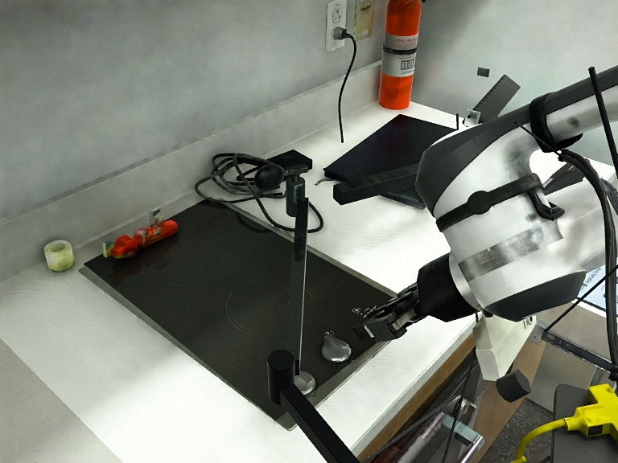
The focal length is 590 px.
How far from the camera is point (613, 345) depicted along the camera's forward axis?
0.386 metres

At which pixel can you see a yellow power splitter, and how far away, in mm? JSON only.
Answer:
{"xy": [603, 423], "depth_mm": 881}

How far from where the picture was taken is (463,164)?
517 millimetres

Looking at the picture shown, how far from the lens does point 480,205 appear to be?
1.670 feet

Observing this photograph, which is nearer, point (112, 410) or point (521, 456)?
point (112, 410)

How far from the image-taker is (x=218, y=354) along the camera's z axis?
2.751ft

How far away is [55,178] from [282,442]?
1.900 ft

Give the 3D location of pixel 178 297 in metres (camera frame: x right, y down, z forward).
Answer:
(-0.206, 0.103, 0.937)

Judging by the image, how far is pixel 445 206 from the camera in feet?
1.755

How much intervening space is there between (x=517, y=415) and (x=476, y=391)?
0.869 meters

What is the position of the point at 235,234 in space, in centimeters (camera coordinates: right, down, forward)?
(-13.4, 0.5, 107.9)

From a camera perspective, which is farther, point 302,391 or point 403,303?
point 302,391

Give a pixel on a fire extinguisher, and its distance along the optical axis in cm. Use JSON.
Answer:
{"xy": [395, 76], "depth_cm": 150.6}

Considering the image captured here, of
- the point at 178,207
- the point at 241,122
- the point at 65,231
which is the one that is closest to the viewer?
the point at 65,231

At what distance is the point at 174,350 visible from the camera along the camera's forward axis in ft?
2.792

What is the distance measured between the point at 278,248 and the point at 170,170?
278mm

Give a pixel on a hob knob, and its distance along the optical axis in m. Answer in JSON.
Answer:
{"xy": [330, 347], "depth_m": 0.839}

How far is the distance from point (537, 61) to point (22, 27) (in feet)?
3.629

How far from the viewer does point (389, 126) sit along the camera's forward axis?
1.425 m

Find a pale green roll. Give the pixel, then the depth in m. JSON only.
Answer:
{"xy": [56, 257], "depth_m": 0.970}

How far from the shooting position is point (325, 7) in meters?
1.329
